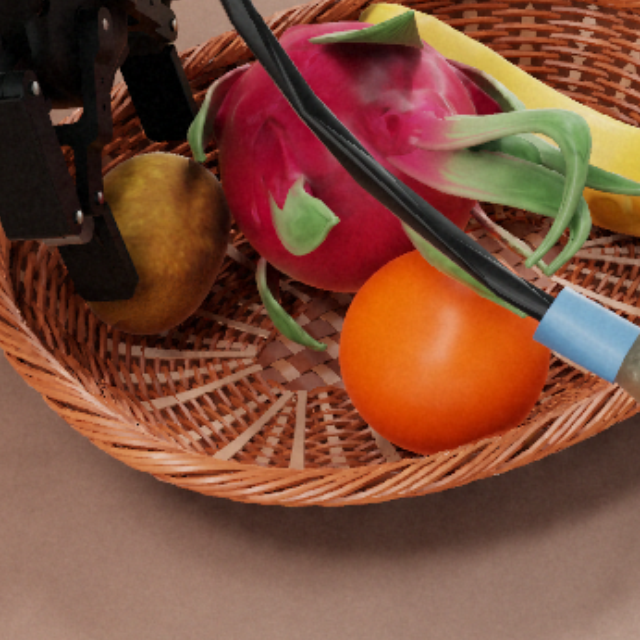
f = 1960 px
Estimate the camera's range to the spot at column 398, row 250. A rough figure will do. Answer: 0.70 m
Depth reading at the pink dragon fruit at pixel column 433, row 139? A rough figure will do. Answer: 0.67 m
Depth check: which is nearer the camera, the spot at column 267, row 58 or the spot at column 270, row 633? Answer: The spot at column 267, row 58
distance camera the spot at column 172, row 17
A rough figure will do. Answer: 0.74 m
